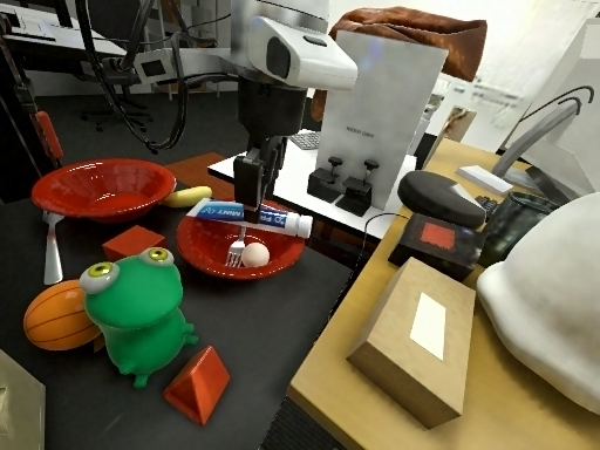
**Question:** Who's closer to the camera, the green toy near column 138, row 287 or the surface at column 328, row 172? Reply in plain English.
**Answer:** The green toy near column 138, row 287 is in front.

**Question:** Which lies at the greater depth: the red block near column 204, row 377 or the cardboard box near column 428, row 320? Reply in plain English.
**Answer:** The cardboard box is further away.

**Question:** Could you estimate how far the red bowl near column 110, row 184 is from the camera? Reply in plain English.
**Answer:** 42.4 centimetres or so.

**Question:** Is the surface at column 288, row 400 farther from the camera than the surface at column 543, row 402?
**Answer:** yes

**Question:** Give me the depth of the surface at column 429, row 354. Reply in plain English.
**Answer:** I'd estimate 22.3 centimetres.

